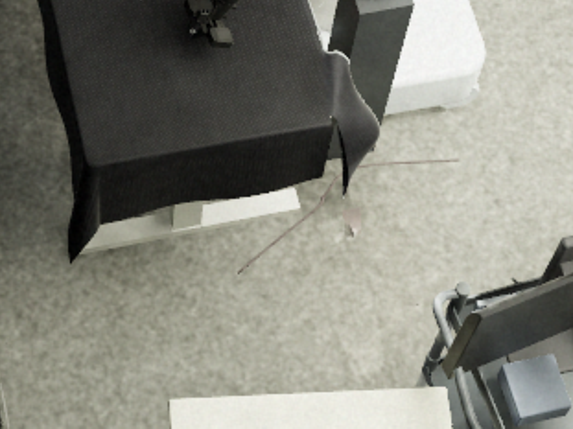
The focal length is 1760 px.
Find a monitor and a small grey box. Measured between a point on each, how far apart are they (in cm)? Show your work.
Monitor: pixel (538, 313), depth ≈ 355.7 cm
Small grey box: pixel (527, 404), depth ≈ 370.4 cm
Gap in the image plane ≈ 21.8 cm
Depth gap = 370.4 - 355.7 = 14.7 cm
Total distance = √(gap in the image plane² + depth gap²) = √(21.8² + 14.7²) = 26.3 cm
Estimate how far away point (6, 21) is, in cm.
518.3
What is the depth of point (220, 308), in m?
4.716
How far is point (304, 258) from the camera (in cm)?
480.1
